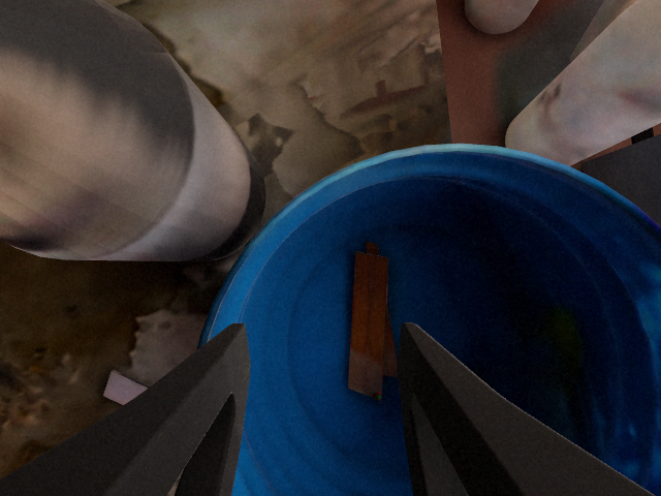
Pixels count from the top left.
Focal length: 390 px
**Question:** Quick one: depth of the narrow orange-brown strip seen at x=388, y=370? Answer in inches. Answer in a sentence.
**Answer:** The distance from the camera to the narrow orange-brown strip seen at x=388, y=370 is 10.1 in.

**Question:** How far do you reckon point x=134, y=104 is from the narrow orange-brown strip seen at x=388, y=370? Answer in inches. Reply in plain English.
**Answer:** Straight-line distance, point x=134, y=104 to the narrow orange-brown strip seen at x=388, y=370: 8.2 in.

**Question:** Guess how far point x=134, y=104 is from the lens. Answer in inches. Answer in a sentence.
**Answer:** Point x=134, y=104 has a depth from the camera of 4.7 in.

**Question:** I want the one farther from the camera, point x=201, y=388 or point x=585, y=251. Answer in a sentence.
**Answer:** Of point x=201, y=388 and point x=585, y=251, the camera is farther from point x=585, y=251.

